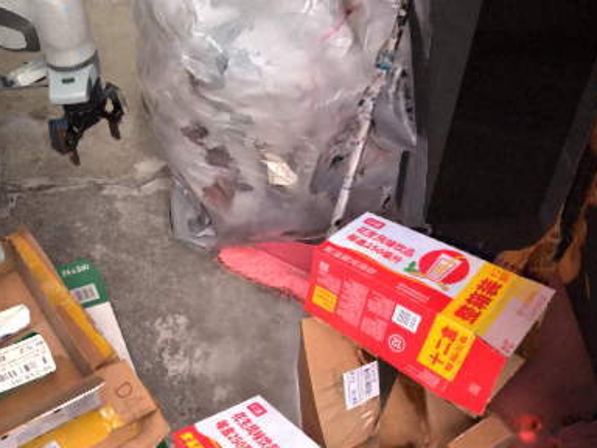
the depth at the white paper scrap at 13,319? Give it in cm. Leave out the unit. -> 245
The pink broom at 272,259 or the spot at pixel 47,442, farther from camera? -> pink broom at 272,259
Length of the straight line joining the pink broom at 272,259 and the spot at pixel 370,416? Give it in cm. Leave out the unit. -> 52
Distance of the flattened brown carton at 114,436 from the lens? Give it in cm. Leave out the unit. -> 238
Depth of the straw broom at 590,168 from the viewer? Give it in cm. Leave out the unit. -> 225
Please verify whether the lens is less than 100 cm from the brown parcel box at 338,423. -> No
